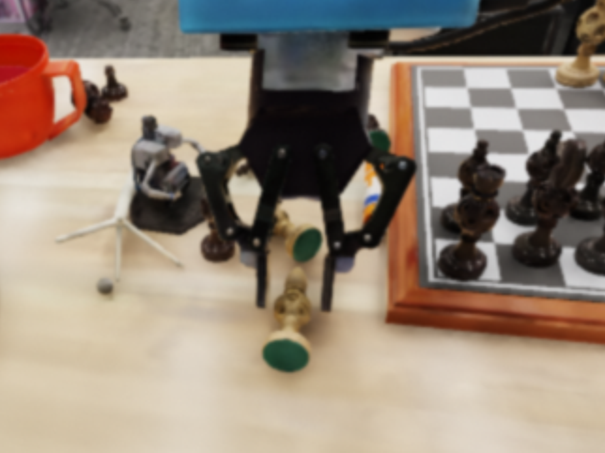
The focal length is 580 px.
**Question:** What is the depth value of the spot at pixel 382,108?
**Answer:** The depth is 25.5 inches.

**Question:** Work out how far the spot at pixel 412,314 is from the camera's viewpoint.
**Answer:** It's roughly 15.8 inches from the lens.

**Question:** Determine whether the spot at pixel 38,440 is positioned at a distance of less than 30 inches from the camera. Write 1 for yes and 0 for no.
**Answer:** 1

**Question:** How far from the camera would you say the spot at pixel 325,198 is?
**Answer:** About 14.6 inches.

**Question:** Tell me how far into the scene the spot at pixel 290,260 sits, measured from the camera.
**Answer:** Depth: 18.1 inches.

